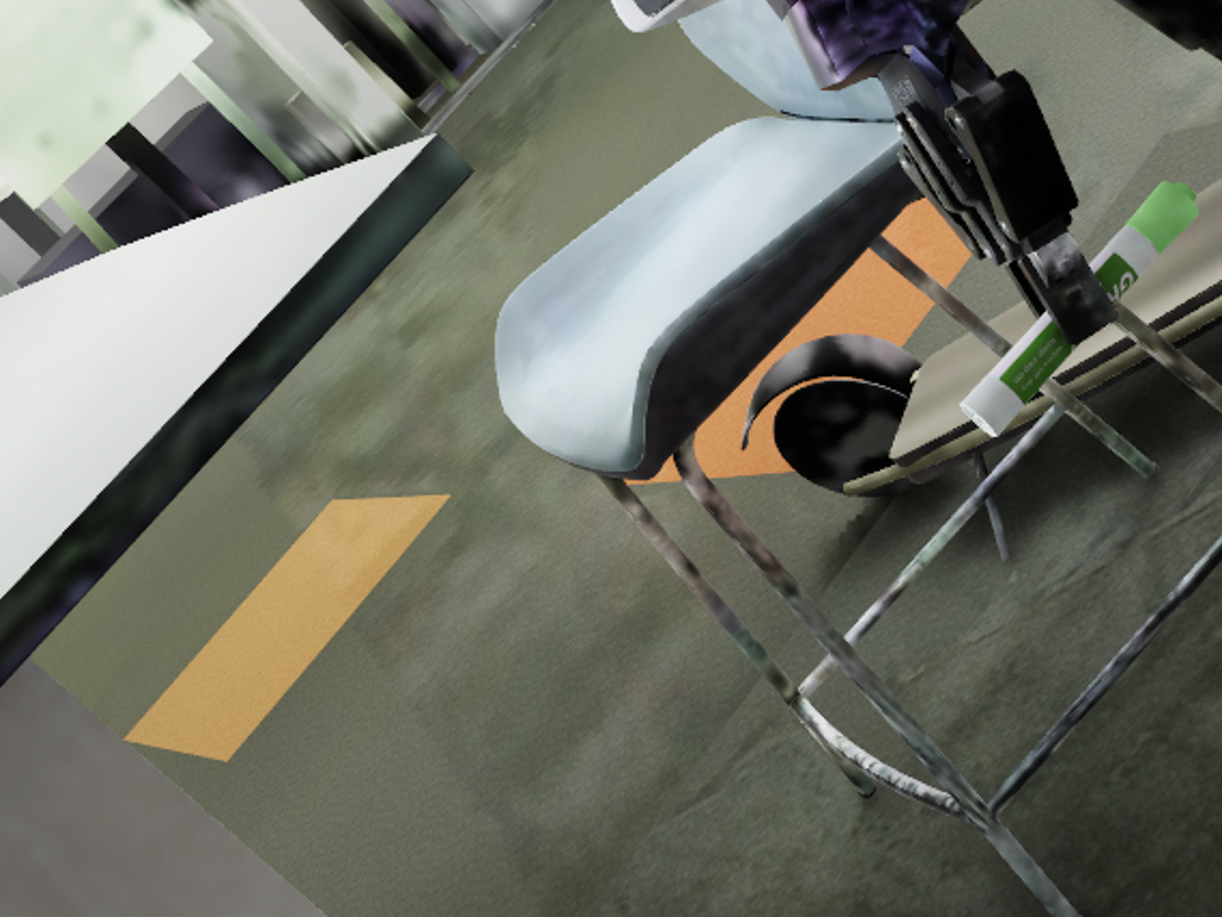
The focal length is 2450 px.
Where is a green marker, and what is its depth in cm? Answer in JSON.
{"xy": [1035, 360], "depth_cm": 90.4}
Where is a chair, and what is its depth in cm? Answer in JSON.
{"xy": [672, 356], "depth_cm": 197.3}
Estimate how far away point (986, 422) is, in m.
0.900
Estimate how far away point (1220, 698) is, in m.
2.302
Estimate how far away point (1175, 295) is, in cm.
268.0
